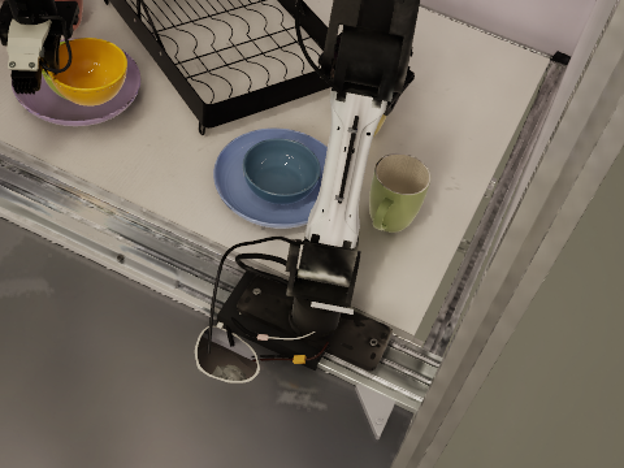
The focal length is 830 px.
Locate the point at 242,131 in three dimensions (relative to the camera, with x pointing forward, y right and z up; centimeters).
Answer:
(135.4, -11.3, 16.5)

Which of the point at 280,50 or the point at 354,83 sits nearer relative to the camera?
the point at 354,83

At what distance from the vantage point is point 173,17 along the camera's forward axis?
1.512 m

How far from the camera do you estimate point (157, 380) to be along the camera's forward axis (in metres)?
1.065

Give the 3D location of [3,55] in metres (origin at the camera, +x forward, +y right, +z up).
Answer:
(1.400, -0.514, 0.298)

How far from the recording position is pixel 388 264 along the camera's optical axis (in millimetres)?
1221

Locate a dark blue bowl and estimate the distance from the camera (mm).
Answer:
[293,178], 1290 mm

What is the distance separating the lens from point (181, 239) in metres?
1.189

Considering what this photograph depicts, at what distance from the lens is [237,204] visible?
49.23 inches

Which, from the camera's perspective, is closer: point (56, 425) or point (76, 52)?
point (56, 425)

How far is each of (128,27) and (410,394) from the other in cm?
83.1

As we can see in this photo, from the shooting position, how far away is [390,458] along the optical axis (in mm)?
1035

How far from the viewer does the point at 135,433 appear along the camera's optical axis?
1.018 metres

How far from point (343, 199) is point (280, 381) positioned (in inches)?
10.73

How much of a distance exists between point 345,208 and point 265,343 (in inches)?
9.51

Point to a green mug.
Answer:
(407, 191)

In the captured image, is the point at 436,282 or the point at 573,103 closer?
the point at 573,103

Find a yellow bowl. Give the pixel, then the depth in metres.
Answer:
[91,77], 1.258 metres

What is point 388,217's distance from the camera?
3.996 ft

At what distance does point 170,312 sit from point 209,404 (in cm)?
14.7
